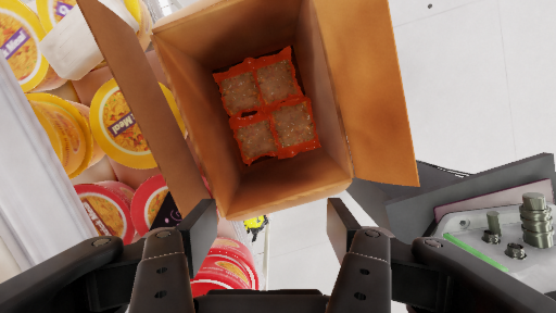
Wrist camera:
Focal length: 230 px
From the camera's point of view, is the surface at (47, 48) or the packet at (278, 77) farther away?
The packet at (278, 77) lies farther out.
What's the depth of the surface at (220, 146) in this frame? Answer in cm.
Its depth is about 51.5 centimetres.
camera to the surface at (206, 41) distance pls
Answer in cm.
Estimated at 44.3 centimetres.
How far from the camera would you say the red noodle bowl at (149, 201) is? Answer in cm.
The depth is 42.6 centimetres.
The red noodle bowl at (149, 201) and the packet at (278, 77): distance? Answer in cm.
44.8 centimetres or so.
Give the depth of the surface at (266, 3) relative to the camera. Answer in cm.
I'd say 36.3 centimetres.
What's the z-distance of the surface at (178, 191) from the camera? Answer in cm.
Approximately 27.3 centimetres.
